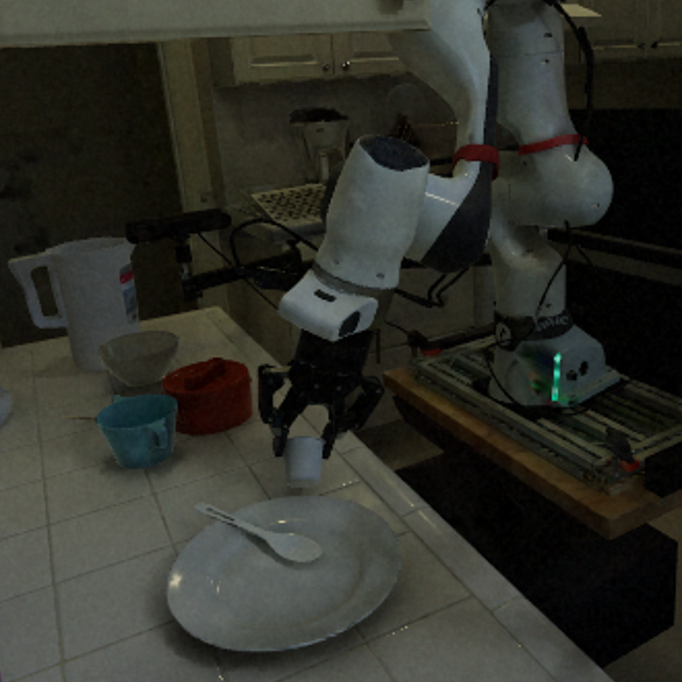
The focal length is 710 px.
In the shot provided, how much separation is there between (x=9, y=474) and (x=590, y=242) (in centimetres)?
104.0

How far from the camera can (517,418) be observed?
1101 millimetres

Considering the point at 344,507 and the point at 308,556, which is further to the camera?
the point at 344,507

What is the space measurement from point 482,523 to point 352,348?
65.2 centimetres

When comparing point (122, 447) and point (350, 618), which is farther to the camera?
point (122, 447)

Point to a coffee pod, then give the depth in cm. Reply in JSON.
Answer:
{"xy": [302, 459], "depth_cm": 77.3}

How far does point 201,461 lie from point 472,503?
41.22 inches

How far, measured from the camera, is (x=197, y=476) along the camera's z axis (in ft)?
2.856

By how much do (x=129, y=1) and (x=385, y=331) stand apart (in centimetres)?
210.1

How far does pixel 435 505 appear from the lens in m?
1.794

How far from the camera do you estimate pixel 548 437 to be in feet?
3.404

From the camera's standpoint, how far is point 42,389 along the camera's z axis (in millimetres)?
1178

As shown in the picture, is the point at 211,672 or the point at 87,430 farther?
the point at 87,430

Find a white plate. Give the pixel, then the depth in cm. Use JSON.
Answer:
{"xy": [282, 608], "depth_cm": 62.9}

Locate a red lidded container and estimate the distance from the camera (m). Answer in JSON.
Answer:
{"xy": [226, 408], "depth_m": 0.967}

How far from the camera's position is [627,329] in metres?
1.195

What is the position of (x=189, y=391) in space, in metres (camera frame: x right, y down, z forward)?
(-0.200, 0.066, 0.970)

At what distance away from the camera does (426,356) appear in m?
1.377

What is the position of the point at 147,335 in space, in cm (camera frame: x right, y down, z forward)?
(-31.9, -1.1, 121.4)

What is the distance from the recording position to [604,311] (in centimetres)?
123.3

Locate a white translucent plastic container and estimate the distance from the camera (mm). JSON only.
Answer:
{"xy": [91, 298], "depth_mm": 1181}
